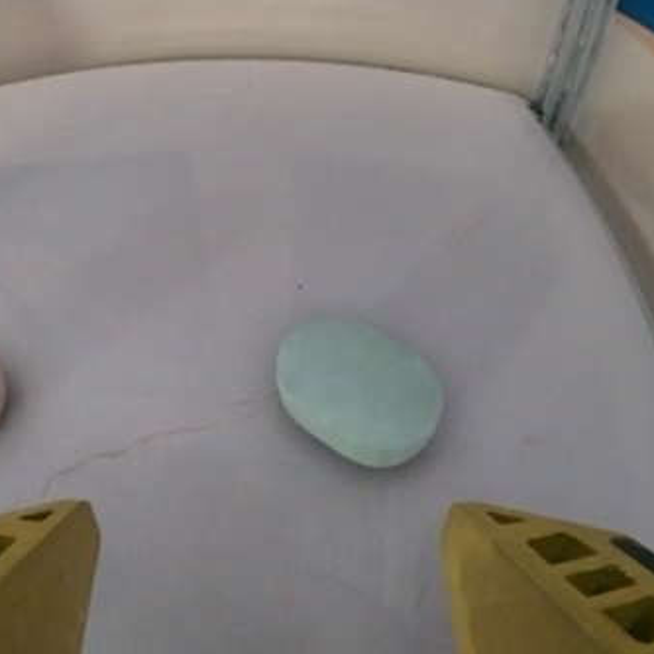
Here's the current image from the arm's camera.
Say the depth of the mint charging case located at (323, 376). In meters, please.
roughly 0.150 m

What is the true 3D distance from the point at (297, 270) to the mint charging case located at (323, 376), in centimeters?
roughly 8.2 cm

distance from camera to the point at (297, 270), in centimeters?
roughly 21.9 cm

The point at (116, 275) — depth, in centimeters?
roughly 20.9 cm

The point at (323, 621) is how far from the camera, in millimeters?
roughly 125 mm

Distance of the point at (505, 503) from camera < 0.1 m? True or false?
false

